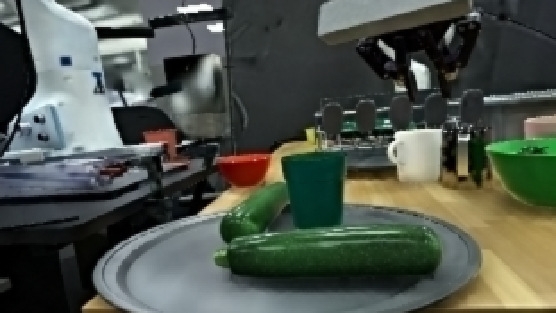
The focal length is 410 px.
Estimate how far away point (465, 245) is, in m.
0.354
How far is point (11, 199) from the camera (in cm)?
63.3
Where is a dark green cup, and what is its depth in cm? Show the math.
Location: (304, 170)
Edge pixels: (287, 190), (344, 190)
Size in pixels = 344 - 287 = 57 px
Actual size ≈ 6.3 cm
Depth = focal length × actual size / size in pixels = 410 × 6.3 / 57 = 45.3 cm
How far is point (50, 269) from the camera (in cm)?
118.6
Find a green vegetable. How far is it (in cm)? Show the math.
Location: (408, 251)
Edge pixels: (214, 255), (443, 249)
Size in pixels = √((443 - 214)² + (255 - 249)²) = 229 px
Actual size ≈ 18.0 cm
Depth = focal length × actual size / size in pixels = 410 × 18.0 / 229 = 32.2 cm
